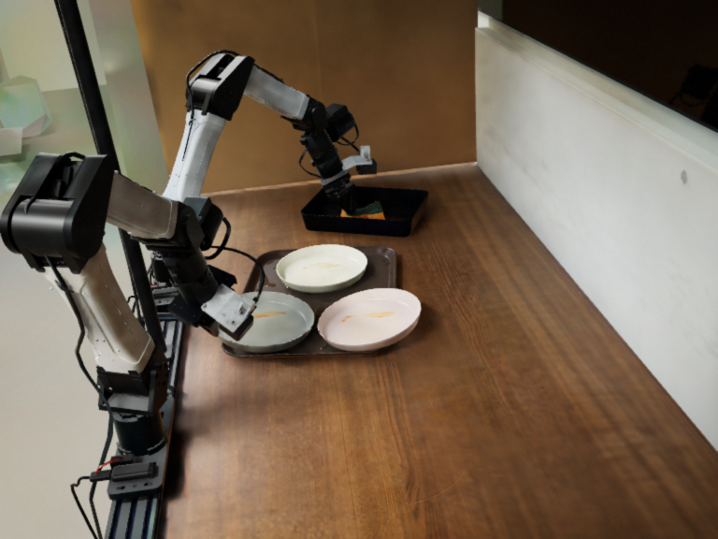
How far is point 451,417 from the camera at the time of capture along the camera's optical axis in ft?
3.699

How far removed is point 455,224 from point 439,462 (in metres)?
0.794

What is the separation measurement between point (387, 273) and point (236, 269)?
1.063 feet

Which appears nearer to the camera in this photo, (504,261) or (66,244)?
(66,244)

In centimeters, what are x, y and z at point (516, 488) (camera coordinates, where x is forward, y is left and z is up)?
(98.9, -20.3, -28.3)

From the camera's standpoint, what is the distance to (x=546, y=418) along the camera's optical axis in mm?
1110

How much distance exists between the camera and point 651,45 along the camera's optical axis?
1.139 m

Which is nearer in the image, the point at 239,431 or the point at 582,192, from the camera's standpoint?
the point at 239,431

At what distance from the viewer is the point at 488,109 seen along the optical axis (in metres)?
1.901

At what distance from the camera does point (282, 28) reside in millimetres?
1868

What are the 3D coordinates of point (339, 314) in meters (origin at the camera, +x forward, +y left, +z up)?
(1.401, 0.035, -0.083)

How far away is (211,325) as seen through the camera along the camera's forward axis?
121.2cm

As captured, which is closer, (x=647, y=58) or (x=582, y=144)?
(x=647, y=58)

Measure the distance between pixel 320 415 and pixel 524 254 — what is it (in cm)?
63.3

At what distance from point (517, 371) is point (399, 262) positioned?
1.460 ft

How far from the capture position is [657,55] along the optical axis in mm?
1124

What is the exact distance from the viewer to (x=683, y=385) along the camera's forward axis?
1092 mm
